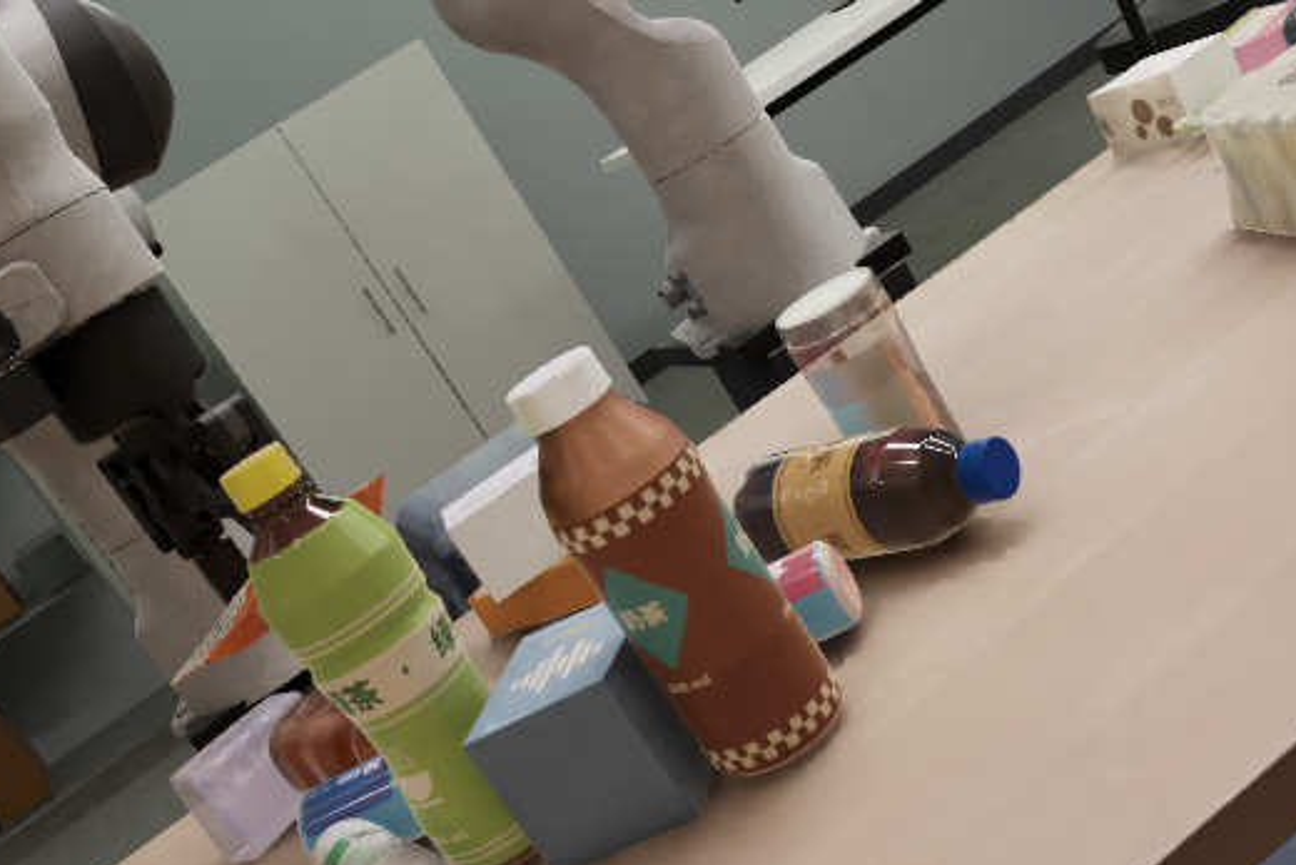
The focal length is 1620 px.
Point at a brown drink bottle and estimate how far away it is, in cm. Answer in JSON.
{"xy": [631, 549], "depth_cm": 60.9}
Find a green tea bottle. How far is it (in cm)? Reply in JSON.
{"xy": [337, 592], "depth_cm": 65.1}
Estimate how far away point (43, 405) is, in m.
0.712
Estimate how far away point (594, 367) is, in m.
0.611
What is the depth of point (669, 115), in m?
1.237
